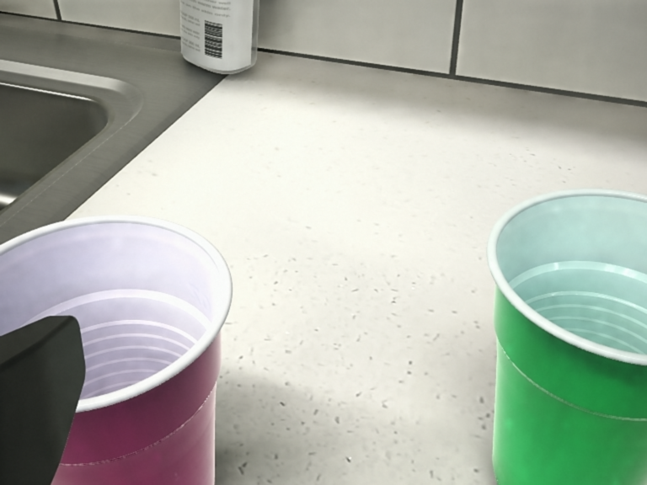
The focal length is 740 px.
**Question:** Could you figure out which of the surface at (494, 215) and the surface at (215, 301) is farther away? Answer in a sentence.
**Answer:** The surface at (494, 215) is farther.

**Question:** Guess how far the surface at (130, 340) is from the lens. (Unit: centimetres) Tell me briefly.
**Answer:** Looks like 29.4 centimeters.

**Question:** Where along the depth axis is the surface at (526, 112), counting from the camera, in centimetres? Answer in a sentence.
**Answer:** It's about 58.7 centimeters away.

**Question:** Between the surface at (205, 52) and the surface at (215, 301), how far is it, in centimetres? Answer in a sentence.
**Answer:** They're about 42.0 centimeters apart.

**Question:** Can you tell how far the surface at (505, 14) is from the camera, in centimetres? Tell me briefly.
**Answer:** About 58.9 centimeters from the camera.

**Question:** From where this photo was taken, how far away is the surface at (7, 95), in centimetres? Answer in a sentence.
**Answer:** It's 65.1 centimeters away.

